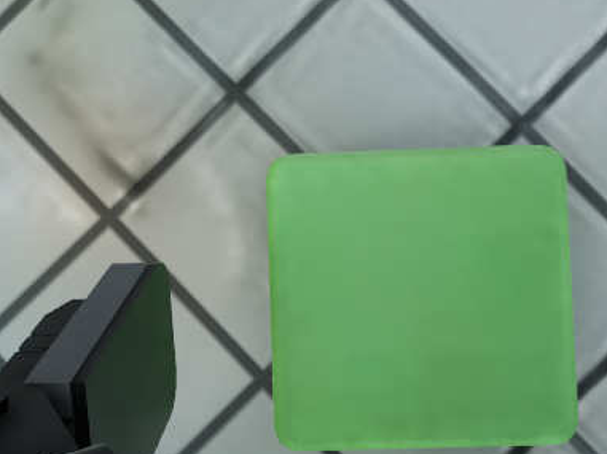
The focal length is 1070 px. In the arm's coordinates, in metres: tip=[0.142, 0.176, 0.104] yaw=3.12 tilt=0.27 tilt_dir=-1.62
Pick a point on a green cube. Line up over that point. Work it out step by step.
Green cube: at (410, 309)
Going straight down, the gripper lands at: (432, 293)
Offset right in the picture ≈ -0.003 m
Offset up in the picture ≈ -0.003 m
Picture right, in the arm's axes = (cos(yaw), sin(yaw)) = (cos(3.12), sin(3.12)) = (-1.000, 0.022)
Picture up, in the arm's axes = (-sin(yaw), cos(yaw)) = (-0.022, -1.000)
Move = offset right · picture right + offset up · picture up = -0.003 · (-1.000, 0.022) + (-0.003) · (-0.022, -1.000) = (0.003, 0.003) m
Target = tip + move = (0.142, 0.176) + (0.003, 0.003) = (0.145, 0.179) m
Length of the move = √(0.003² + 0.003²) = 0.004 m
Lined up before moving (within 0.02 m)? 0.004 < 0.02, so yes
